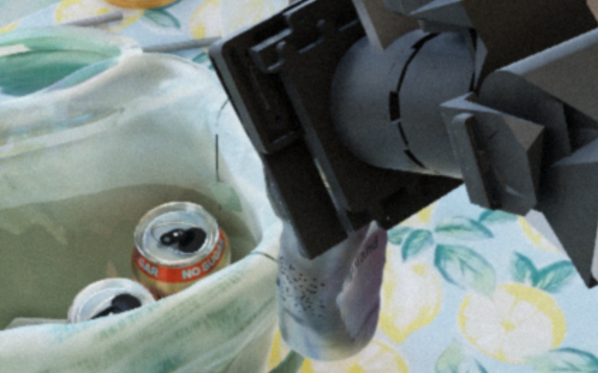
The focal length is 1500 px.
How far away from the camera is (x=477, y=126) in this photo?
0.48 metres

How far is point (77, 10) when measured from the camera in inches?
53.21

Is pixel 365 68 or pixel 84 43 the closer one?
pixel 365 68

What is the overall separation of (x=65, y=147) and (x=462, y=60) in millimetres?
487

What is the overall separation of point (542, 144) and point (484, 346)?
0.65m

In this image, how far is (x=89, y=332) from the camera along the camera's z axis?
2.747 ft

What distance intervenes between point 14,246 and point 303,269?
13.63 inches

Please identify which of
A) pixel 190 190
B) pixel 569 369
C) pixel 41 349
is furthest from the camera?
pixel 569 369

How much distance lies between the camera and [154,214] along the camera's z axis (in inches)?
38.11

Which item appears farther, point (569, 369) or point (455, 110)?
point (569, 369)

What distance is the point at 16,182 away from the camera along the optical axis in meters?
0.97

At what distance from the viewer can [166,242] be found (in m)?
0.95

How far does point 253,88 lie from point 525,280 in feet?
1.83

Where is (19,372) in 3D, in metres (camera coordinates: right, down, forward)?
(-0.156, 0.103, 0.836)

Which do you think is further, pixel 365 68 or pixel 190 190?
pixel 190 190

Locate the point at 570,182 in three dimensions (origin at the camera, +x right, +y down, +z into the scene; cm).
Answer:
(8.1, -0.1, 45.1)

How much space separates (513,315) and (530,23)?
625 millimetres

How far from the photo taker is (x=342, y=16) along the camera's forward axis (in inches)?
24.12

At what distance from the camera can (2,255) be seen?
3.303 feet

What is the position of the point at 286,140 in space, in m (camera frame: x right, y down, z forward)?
(-0.005, -0.019, 0.619)

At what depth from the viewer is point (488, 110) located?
47.7 cm

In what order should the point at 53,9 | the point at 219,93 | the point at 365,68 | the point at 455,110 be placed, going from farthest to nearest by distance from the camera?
the point at 53,9
the point at 219,93
the point at 365,68
the point at 455,110

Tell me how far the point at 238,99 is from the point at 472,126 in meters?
0.16
